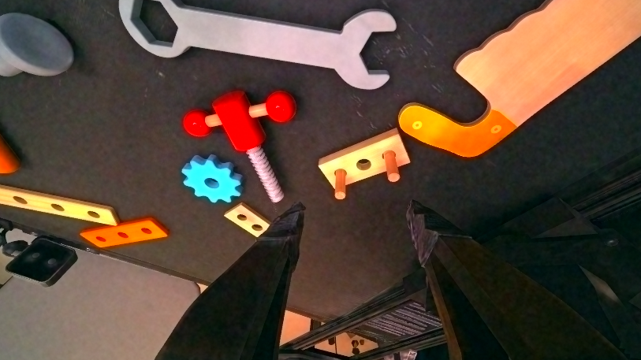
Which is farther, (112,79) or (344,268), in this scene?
(344,268)

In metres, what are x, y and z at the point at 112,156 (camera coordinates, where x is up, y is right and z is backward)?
(0.022, -0.188, -0.237)

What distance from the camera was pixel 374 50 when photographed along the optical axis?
157mm

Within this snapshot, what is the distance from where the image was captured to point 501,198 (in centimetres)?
23.2

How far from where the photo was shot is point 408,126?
18.3 centimetres

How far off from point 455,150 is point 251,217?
0.207 m

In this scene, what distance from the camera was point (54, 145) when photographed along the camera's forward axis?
0.768ft

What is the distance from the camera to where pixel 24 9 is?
16.1 centimetres

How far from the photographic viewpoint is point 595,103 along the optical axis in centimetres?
16.6

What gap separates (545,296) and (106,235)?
0.409 meters

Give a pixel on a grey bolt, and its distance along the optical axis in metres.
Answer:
[17, 44], 0.148 metres

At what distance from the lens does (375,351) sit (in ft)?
1.838

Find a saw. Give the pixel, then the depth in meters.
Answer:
(548,41), 0.139 meters

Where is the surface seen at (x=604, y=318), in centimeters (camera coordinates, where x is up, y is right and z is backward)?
(-10.8, 22.2, -18.8)

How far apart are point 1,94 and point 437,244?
32.4cm

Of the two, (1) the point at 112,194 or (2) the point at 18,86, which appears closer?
(2) the point at 18,86

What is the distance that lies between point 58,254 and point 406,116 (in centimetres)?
43.9

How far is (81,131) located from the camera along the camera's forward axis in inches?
8.71

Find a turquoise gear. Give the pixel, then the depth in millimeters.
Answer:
(228, 183), 235 millimeters

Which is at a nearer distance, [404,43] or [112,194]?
[404,43]
